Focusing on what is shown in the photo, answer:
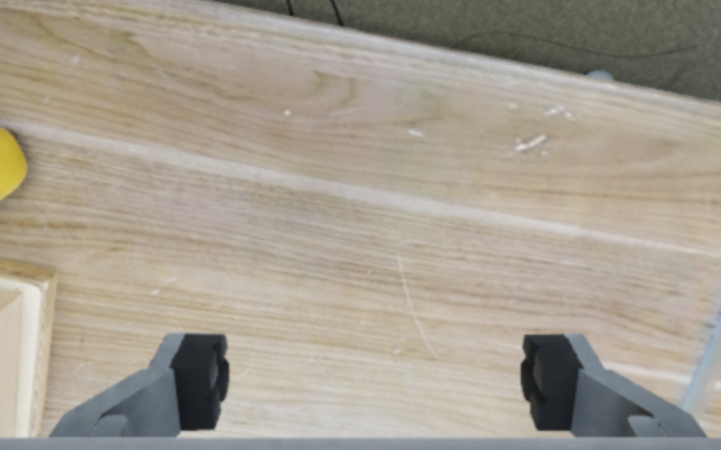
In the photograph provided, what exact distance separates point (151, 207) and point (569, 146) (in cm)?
31.1

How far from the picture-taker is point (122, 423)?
0.408 feet

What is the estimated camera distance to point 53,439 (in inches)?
4.36

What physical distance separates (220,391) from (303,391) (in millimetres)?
361

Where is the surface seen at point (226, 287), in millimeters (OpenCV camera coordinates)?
(-104, 47, 473)

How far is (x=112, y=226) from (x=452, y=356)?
283 millimetres

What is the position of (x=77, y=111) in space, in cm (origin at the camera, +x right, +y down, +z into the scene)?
(-20.2, -8.2, 42.4)

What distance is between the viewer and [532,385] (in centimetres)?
15.5

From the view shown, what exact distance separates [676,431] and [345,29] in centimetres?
33.7

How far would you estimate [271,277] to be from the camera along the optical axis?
1.538ft

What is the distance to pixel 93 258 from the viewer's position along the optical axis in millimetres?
466

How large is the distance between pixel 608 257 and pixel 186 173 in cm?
32.2

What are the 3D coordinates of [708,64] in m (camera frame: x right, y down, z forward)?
(0.739, -0.341, 1.236)

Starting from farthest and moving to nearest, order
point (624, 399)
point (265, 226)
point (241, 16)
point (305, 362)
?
point (305, 362) > point (265, 226) > point (241, 16) > point (624, 399)

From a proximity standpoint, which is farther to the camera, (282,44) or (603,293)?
(603,293)

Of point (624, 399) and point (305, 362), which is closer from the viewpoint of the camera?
point (624, 399)

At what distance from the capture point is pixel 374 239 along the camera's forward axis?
1.493 feet

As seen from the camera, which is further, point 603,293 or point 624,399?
point 603,293

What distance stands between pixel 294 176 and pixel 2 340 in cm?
23.4

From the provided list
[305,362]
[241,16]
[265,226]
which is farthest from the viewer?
[305,362]

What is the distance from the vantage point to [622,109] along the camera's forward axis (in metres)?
0.41

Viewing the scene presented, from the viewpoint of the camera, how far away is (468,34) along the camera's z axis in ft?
4.01

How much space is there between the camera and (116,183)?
0.44 m
